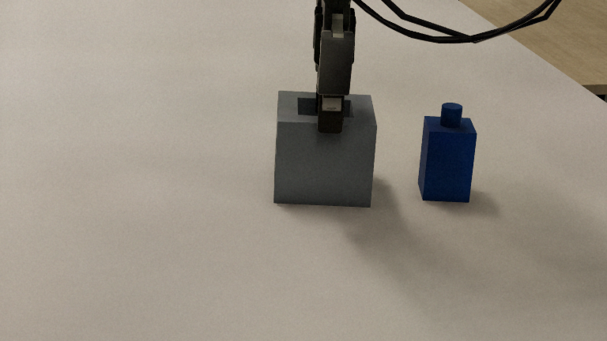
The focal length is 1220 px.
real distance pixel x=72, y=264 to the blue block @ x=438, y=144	35.8 cm
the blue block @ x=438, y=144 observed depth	113.1 cm
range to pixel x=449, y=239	107.4 cm
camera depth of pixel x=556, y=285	100.2 cm
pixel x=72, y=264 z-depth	98.8 cm
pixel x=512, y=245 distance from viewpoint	106.9 cm
